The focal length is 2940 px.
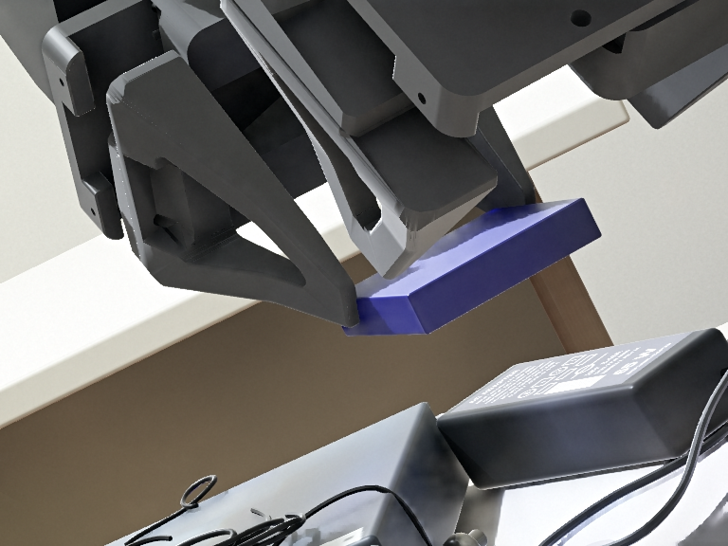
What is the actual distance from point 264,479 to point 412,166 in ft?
1.570

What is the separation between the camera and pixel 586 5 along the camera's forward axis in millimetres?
543

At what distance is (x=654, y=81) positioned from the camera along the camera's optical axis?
0.568 m

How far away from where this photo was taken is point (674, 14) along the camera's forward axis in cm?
55.3

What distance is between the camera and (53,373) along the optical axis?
6.188 ft

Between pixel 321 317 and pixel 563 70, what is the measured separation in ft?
4.570

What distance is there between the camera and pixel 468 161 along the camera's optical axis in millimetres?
557

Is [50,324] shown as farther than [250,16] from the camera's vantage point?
Yes

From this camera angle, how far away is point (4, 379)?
1.911 metres

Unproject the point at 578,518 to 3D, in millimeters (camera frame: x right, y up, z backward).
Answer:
(66, -76, -909)

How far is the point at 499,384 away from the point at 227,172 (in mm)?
323

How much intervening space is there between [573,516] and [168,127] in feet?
0.881

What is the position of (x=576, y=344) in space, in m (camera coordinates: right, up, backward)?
(0.144, -0.049, -1.997)

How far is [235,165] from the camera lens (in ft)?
2.318

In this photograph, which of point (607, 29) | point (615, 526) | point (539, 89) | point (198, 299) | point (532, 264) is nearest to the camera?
point (607, 29)

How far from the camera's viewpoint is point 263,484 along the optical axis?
101.4 cm

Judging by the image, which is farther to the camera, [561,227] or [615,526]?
[615,526]
